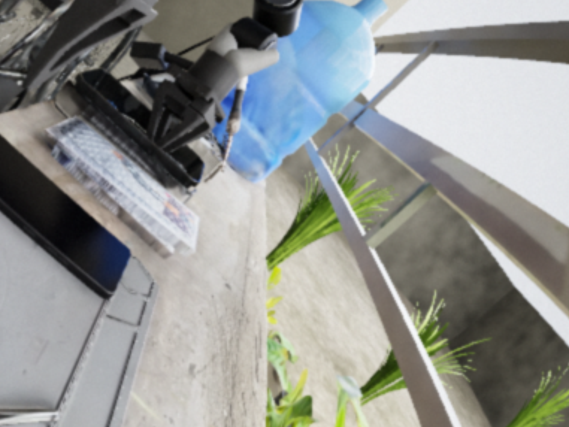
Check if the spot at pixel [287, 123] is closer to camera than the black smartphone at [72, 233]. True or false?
false

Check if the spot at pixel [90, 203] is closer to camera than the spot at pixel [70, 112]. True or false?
true

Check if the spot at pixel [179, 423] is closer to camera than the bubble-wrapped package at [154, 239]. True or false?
true

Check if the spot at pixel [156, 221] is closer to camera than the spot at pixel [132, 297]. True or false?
false

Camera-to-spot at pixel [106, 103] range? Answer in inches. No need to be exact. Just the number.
20

